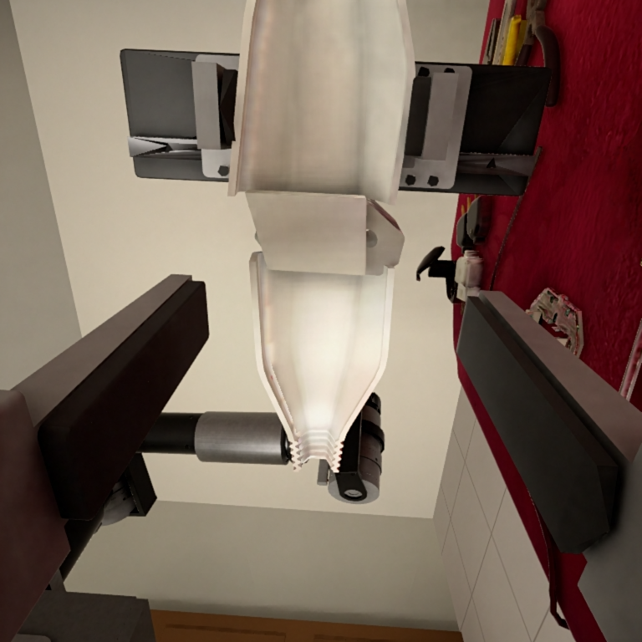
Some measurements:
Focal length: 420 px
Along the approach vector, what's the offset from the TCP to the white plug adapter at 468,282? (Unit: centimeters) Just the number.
32.9

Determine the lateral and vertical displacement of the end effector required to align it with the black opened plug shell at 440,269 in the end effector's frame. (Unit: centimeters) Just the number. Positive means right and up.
(+11.7, -11.0)

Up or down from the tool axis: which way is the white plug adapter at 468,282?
down

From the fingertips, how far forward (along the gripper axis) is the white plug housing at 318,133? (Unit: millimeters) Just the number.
15

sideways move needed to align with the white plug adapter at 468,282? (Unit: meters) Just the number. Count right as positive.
+0.132

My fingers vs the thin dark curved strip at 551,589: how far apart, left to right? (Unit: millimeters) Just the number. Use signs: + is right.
+135

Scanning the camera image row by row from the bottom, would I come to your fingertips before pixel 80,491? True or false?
false

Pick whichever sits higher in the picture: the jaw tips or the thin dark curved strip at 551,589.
the jaw tips

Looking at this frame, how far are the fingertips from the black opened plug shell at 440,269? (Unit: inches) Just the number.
16.6

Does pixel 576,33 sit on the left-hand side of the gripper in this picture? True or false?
false

